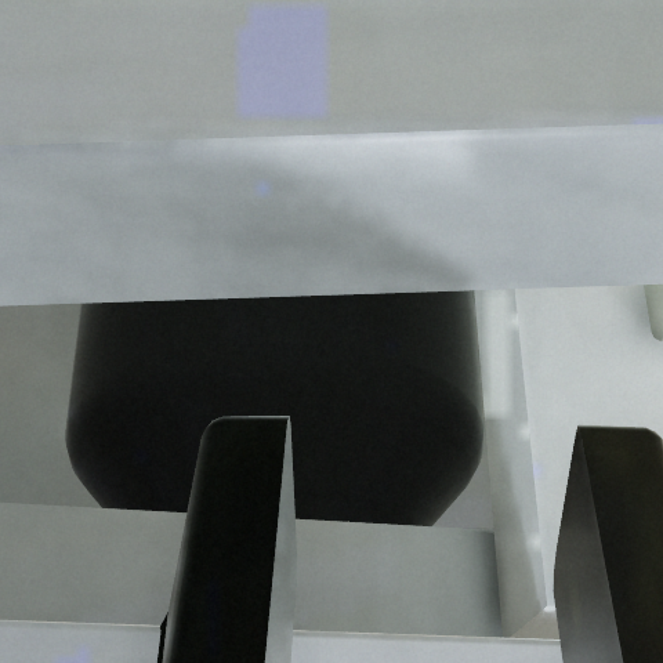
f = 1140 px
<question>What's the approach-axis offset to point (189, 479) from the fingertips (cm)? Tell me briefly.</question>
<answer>20.9 cm forward.</answer>
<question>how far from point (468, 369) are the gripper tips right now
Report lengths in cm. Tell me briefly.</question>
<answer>34.8 cm.</answer>
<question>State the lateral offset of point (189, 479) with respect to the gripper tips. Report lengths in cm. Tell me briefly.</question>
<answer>Roughly 7.1 cm left for point (189, 479).</answer>
